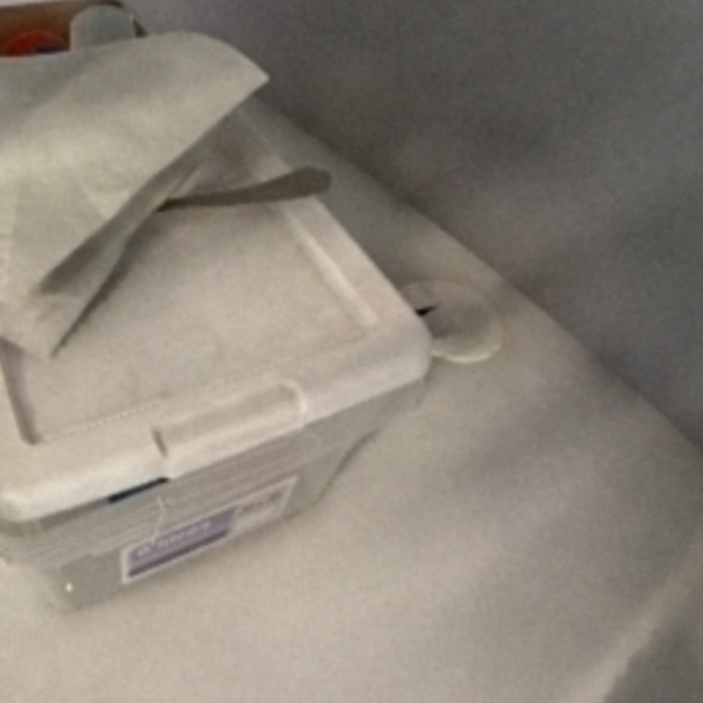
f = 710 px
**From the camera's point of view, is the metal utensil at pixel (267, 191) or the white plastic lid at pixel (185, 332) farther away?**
The metal utensil.

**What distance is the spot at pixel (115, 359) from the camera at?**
Approximately 29.1 centimetres.

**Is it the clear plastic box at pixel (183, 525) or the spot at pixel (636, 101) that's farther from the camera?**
The spot at pixel (636, 101).

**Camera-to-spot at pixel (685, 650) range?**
Approximately 37.3 centimetres.

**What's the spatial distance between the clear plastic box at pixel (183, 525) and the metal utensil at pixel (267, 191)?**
Approximately 17.8 centimetres.

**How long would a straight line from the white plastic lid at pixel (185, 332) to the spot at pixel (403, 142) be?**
Approximately 35.7 centimetres.

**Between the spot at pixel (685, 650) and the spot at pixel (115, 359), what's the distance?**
Approximately 36.0 centimetres.

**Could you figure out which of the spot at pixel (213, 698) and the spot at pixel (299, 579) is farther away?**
The spot at pixel (299, 579).

